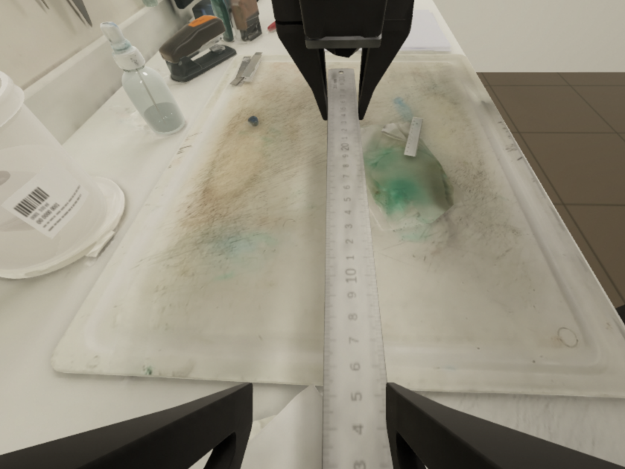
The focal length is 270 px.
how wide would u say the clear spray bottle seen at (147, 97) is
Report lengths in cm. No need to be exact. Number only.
5
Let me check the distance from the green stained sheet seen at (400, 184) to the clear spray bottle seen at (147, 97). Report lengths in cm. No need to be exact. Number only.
31
